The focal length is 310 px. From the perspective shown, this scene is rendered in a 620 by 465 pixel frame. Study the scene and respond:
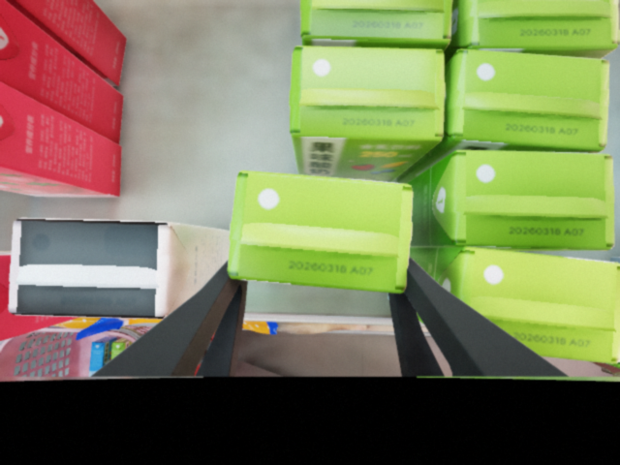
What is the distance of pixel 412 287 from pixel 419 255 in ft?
0.230

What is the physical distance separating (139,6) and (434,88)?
0.803 feet

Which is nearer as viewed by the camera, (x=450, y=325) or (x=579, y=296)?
(x=450, y=325)

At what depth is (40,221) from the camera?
12.4 cm

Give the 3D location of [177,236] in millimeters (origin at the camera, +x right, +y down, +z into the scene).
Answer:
(-56, 2, 131)

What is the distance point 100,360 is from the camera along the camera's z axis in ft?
3.091

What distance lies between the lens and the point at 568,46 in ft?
0.424

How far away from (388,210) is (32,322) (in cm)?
18.3

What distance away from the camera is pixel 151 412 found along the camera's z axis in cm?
1.6

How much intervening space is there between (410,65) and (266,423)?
14.4 centimetres

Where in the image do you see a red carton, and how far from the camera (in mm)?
[71, 91], 184 mm

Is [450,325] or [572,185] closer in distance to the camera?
[450,325]

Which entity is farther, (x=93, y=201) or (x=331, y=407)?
(x=93, y=201)

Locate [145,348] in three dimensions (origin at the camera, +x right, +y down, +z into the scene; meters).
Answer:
(-0.040, 0.028, 0.076)

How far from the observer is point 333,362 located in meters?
1.471

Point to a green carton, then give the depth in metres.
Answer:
[319,234], 0.108 metres

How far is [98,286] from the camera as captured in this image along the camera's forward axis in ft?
0.397

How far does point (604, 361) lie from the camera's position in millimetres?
118

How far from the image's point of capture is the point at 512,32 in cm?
12.9
